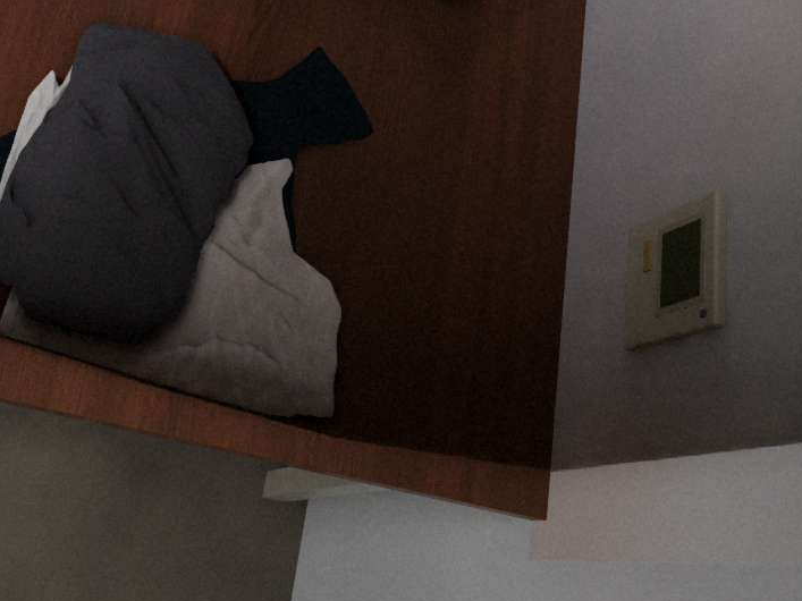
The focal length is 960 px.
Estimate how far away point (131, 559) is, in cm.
151.2
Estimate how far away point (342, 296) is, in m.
0.976
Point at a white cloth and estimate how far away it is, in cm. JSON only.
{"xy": [30, 125], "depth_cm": 89.6}
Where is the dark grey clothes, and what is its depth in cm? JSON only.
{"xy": [159, 182], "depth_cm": 90.1}
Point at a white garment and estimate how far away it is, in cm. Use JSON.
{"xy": [281, 330], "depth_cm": 92.4}
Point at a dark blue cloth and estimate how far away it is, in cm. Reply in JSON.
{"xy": [301, 100], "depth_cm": 101.9}
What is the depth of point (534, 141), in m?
1.134
